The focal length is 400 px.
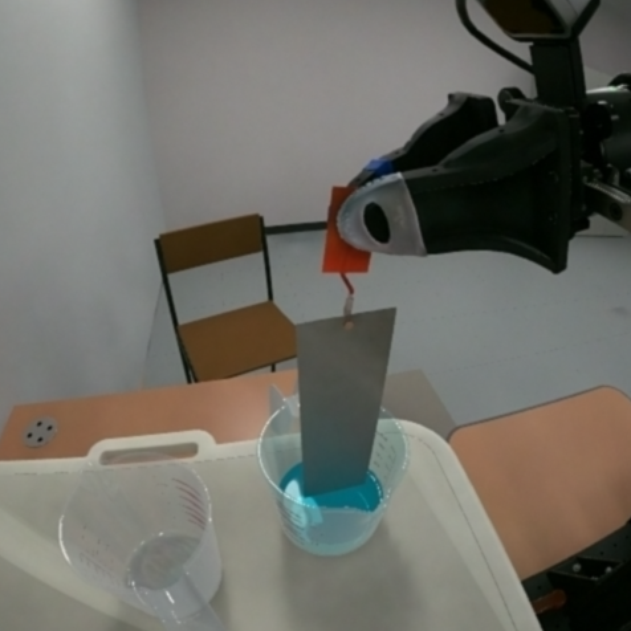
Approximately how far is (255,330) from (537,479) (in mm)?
1097

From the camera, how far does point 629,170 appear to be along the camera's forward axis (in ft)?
0.38

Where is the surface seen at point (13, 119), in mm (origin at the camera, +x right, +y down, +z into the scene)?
(-761, -524, 745)

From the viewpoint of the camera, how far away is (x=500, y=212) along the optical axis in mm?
130

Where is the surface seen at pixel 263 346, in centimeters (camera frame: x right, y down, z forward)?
(-17.8, 10.6, 135.8)

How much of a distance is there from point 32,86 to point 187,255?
808mm

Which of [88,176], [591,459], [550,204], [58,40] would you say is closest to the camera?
[550,204]

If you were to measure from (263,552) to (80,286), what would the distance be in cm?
124.9

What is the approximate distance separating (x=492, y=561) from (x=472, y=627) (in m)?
0.05

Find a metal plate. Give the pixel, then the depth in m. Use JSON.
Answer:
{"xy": [340, 443], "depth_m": 0.218}

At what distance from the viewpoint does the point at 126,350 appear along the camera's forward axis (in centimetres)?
167.4

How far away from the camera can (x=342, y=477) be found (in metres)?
0.24

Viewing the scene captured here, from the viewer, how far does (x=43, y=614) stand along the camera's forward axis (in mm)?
181

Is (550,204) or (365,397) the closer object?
(550,204)

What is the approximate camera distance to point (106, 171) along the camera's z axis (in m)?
1.60

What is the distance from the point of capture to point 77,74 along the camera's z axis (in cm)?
118.5

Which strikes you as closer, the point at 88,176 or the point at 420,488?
the point at 420,488

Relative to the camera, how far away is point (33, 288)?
863 millimetres
